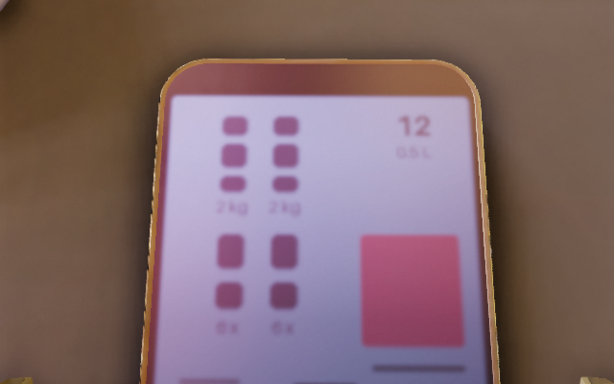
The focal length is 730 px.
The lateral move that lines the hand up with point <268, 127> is 9 millimetres to the left.
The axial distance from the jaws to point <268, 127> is 35 millimetres.
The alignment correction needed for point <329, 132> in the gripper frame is 6 millimetres to the right and 41 millimetres up.
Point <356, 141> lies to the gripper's right.
